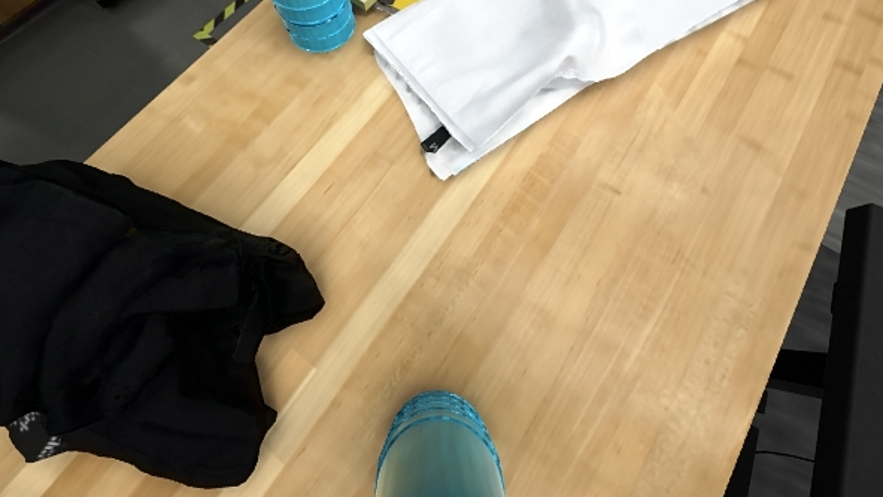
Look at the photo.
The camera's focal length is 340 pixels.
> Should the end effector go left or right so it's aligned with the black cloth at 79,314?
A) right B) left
B)
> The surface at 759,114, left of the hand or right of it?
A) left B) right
B)
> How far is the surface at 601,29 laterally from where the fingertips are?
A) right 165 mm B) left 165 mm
A)
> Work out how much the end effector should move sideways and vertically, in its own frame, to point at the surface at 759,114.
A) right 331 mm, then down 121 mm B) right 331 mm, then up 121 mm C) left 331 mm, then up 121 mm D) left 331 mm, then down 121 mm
B)
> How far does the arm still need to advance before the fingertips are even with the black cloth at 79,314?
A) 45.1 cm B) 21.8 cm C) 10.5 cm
C)
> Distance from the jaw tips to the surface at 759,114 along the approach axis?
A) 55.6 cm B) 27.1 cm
B)
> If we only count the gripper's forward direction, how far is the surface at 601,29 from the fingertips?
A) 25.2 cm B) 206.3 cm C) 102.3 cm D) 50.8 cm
A)
